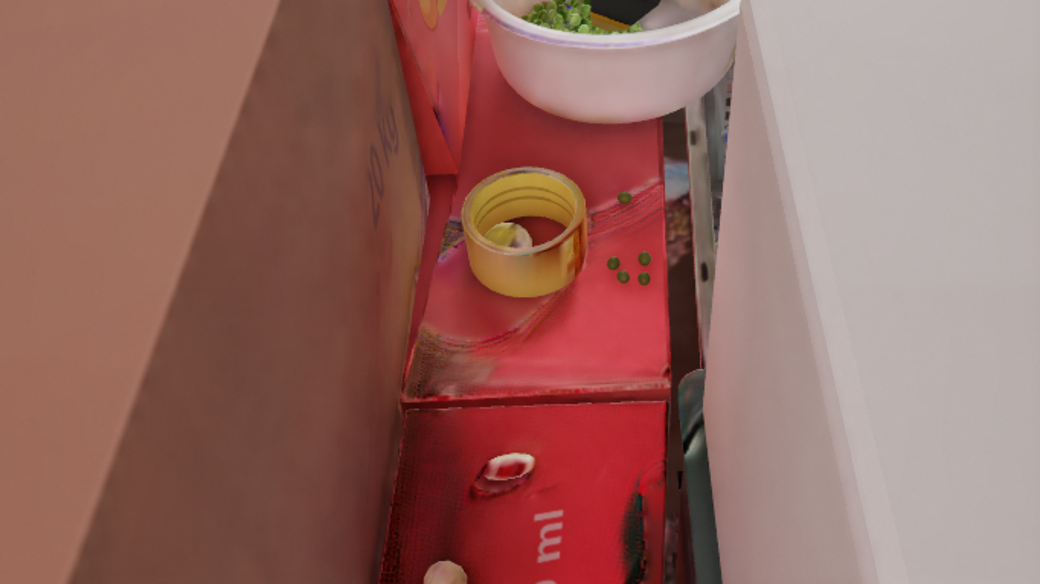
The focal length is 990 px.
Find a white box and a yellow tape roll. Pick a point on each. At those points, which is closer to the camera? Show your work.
White box: at (767, 545), depth ≈ 36.6 cm
Yellow tape roll: at (555, 267), depth ≈ 70.8 cm
Depths: 36.6 < 70.8
Closer: white box
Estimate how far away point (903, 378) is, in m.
0.255
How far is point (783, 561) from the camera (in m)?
0.334
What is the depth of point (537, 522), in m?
0.611
